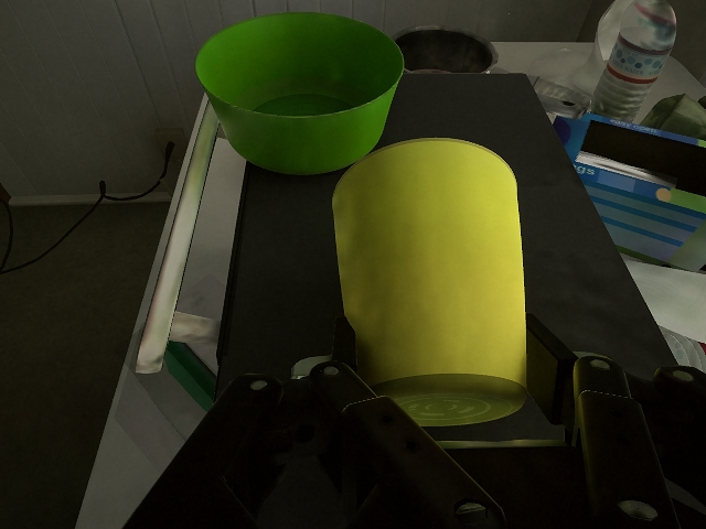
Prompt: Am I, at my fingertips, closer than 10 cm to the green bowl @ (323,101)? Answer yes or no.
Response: No

